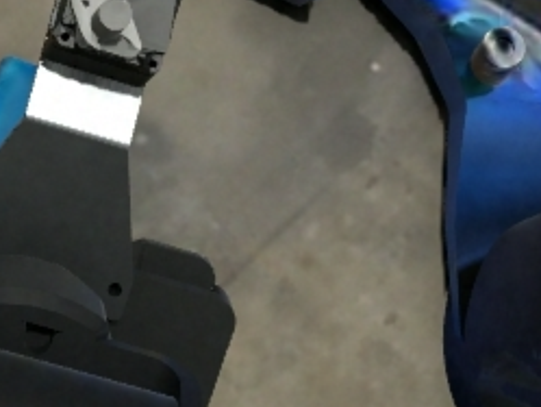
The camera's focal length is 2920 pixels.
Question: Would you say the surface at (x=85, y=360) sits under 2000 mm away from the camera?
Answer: yes

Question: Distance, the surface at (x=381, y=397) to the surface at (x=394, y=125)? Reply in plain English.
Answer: My estimate is 84 mm.

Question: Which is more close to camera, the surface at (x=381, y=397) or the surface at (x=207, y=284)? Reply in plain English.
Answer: The surface at (x=207, y=284) is closest.

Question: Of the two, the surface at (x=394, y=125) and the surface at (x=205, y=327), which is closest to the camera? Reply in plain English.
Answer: Going with the surface at (x=205, y=327).

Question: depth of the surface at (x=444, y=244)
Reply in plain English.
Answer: Somewhere near 875 mm.

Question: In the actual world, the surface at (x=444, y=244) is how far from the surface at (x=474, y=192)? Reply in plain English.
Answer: It comes to 28 mm.

